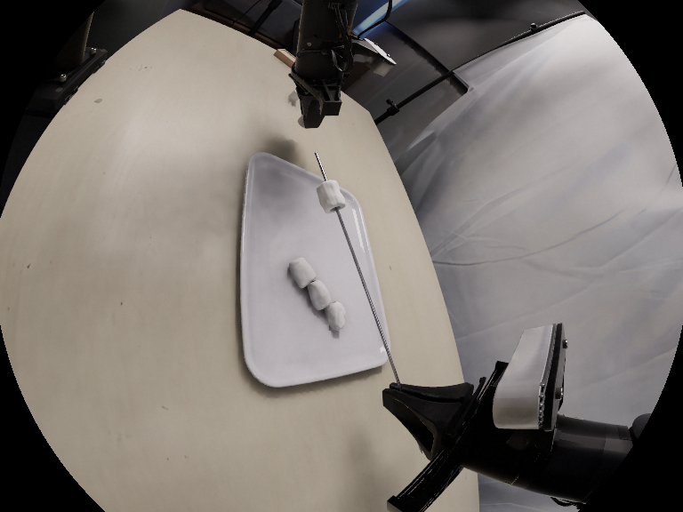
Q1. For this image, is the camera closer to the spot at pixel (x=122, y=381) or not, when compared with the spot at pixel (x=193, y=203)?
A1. yes

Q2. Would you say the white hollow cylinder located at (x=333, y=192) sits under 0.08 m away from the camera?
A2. no

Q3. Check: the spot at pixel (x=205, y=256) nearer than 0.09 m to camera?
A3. no

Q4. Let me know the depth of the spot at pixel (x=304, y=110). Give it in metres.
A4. ~0.272 m

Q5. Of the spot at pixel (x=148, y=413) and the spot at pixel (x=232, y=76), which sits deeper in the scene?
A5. the spot at pixel (x=232, y=76)

